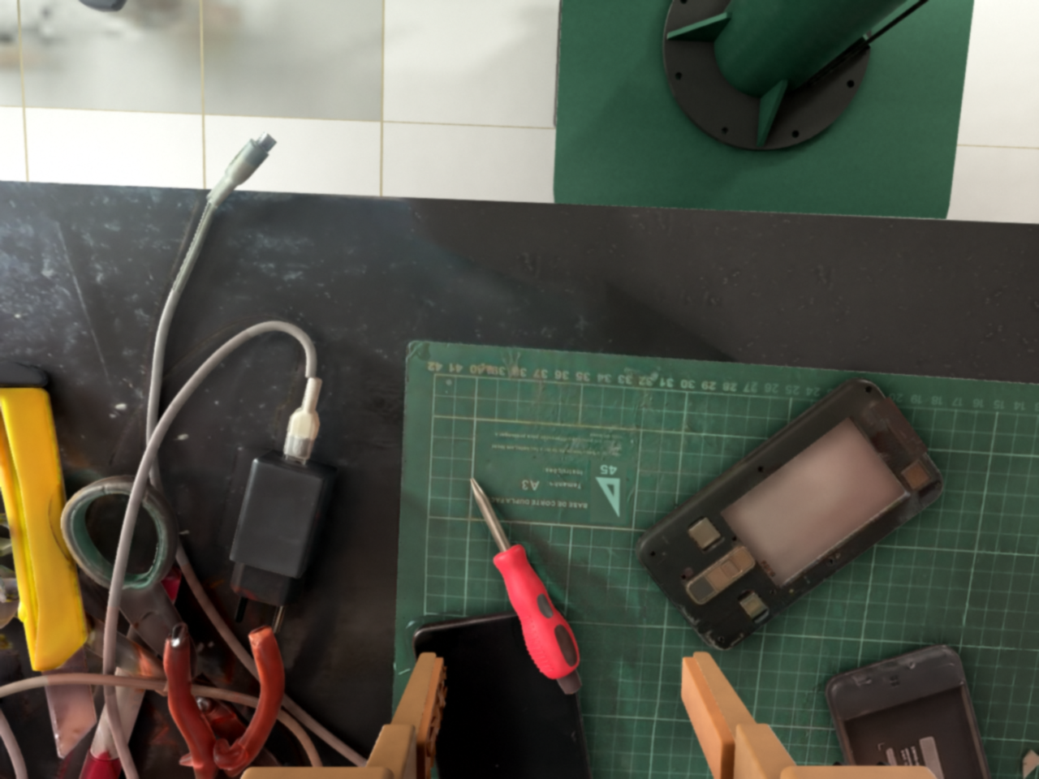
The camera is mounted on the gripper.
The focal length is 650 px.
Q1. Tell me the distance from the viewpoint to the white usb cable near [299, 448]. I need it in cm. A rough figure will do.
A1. About 30 cm.

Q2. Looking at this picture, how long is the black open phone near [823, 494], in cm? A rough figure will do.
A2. About 14 cm.

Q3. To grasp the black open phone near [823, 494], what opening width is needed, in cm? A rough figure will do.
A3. About 7 cm.

